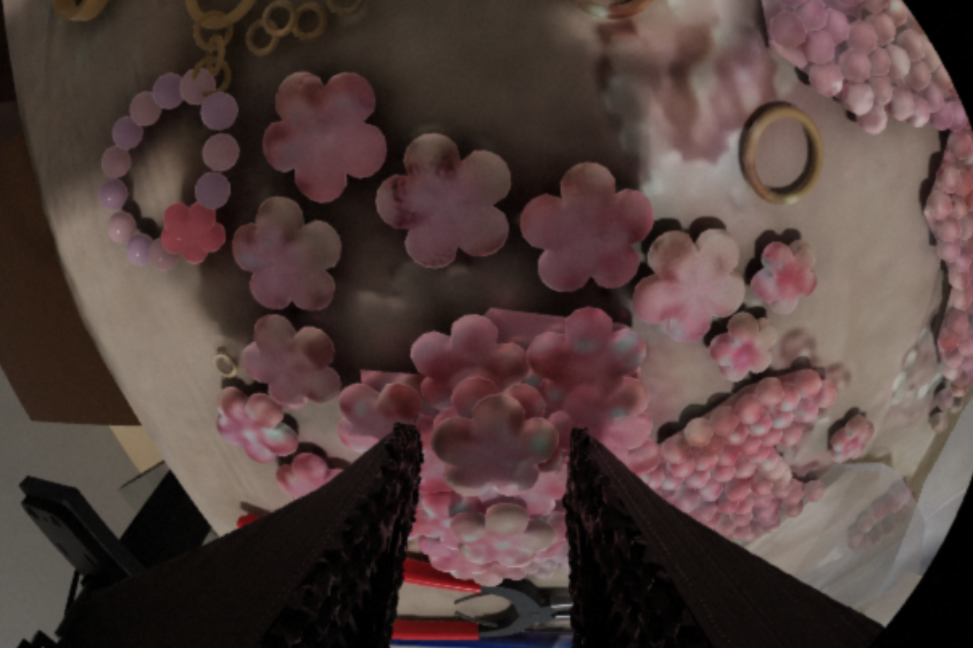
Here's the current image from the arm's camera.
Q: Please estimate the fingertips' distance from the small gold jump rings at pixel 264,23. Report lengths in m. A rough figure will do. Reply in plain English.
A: The straight-line distance between the gripper tips and the small gold jump rings at pixel 264,23 is 0.11 meters.
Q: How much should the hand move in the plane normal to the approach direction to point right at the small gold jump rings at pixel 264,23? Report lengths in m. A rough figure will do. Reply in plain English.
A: Aligning the claw with the small gold jump rings at pixel 264,23 in the gripper frame takes 0.05 meters left and 0.09 meters up.
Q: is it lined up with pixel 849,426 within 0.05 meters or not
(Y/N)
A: N.
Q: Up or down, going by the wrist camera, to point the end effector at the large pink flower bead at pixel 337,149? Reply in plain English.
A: Aiming the end effector at the large pink flower bead at pixel 337,149 requires, in the camera image, a move up.
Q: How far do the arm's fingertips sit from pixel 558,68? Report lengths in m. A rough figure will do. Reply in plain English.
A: Measured at the fingertips, my distance to pixel 558,68 is 0.08 meters.
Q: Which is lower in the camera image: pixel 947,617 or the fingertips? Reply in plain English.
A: In the camera image, pixel 947,617 appears lower than the fingertips.
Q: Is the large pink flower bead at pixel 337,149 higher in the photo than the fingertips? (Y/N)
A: Y.
